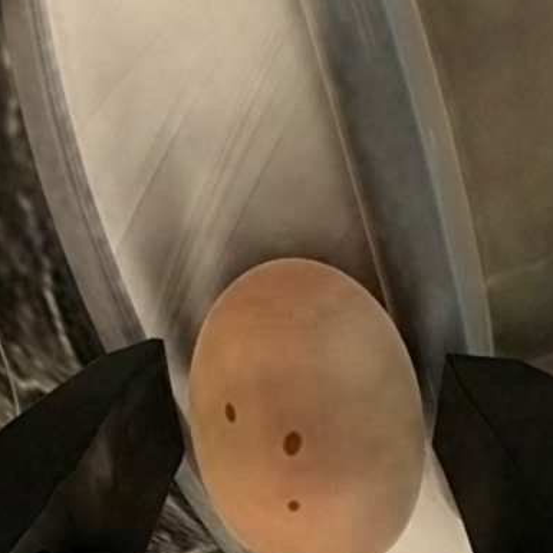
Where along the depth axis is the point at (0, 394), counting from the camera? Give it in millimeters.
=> 102 mm
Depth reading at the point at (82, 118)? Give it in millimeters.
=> 81 mm
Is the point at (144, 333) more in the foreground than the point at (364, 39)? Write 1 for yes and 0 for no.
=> 0
